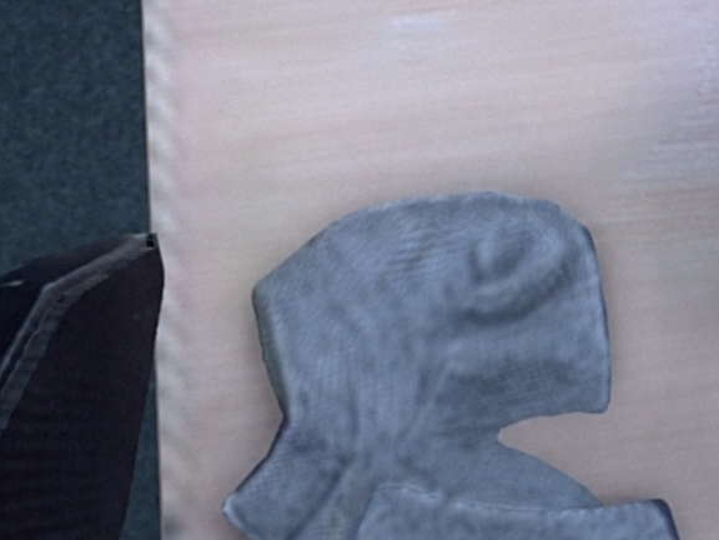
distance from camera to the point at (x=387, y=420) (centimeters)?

17.0

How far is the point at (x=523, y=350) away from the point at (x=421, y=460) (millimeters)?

29

